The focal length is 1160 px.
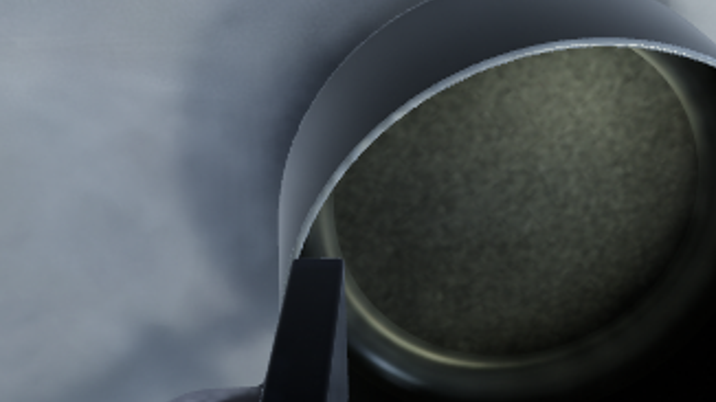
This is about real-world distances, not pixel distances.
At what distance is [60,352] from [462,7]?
18.5 cm

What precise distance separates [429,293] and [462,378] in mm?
37

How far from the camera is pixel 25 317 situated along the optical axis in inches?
15.63

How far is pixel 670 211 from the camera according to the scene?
1.298 feet

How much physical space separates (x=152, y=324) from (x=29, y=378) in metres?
0.046

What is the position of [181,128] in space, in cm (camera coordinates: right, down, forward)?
(-5.6, -2.3, 37.1)

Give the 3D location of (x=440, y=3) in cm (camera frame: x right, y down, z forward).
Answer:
(2.4, -5.8, 33.6)

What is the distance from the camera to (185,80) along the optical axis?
364 millimetres

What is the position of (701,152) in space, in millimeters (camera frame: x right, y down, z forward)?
(117, -16, 386)

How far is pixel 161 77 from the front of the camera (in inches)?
14.31

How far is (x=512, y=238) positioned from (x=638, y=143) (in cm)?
5.3

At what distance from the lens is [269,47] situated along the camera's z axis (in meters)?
0.362

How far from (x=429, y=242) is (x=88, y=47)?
12.7 centimetres

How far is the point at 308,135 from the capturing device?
0.340 m

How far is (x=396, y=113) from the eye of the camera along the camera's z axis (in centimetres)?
28.9

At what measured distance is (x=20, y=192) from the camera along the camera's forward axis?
377mm

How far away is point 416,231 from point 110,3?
0.403 ft

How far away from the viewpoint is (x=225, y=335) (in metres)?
0.407
